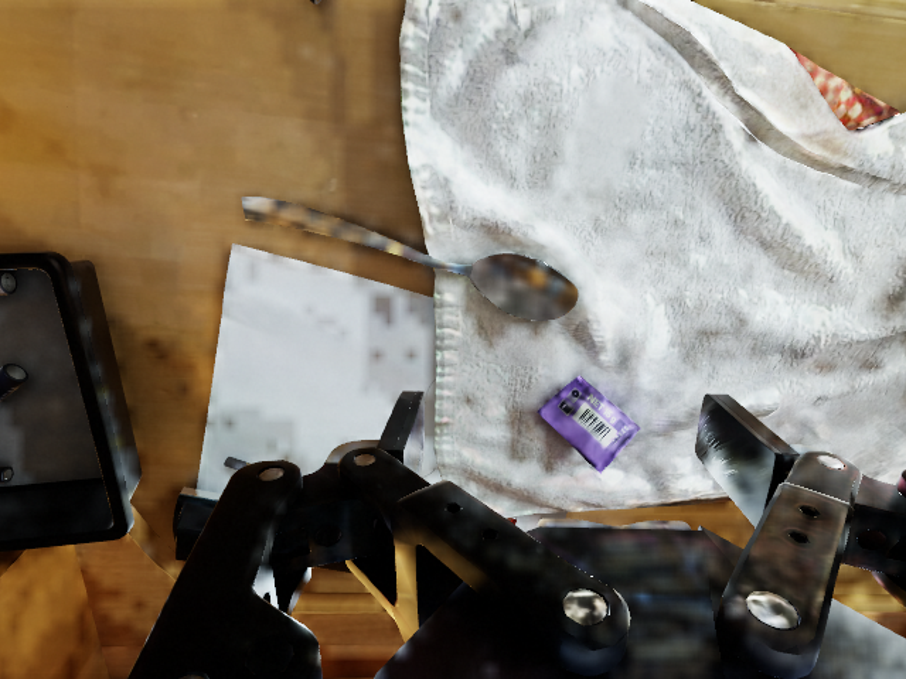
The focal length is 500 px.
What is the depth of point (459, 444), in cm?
36.7
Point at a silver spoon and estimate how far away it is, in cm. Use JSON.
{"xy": [520, 273], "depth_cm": 31.9}
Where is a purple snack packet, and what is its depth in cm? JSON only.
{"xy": [589, 427], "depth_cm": 35.2}
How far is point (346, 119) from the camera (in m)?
0.28
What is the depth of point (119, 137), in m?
0.28
